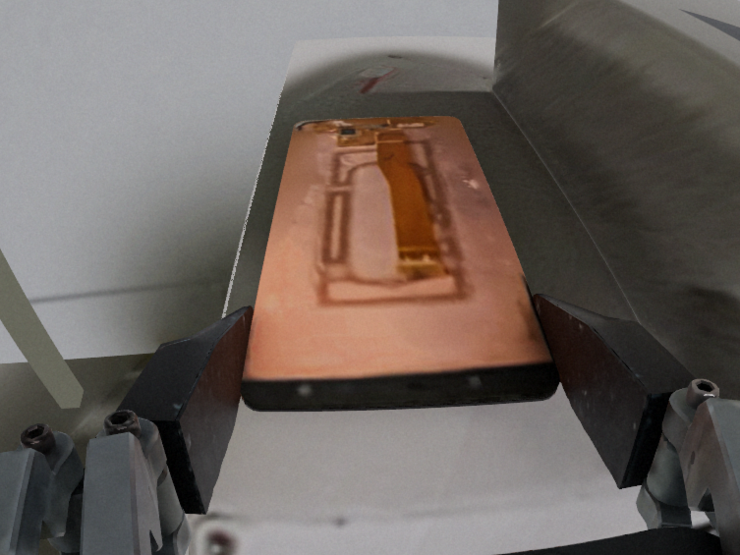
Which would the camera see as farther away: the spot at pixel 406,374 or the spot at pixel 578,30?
the spot at pixel 578,30
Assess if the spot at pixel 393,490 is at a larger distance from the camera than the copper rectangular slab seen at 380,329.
no
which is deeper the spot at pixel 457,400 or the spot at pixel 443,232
the spot at pixel 443,232
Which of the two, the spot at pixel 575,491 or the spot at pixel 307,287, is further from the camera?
the spot at pixel 307,287
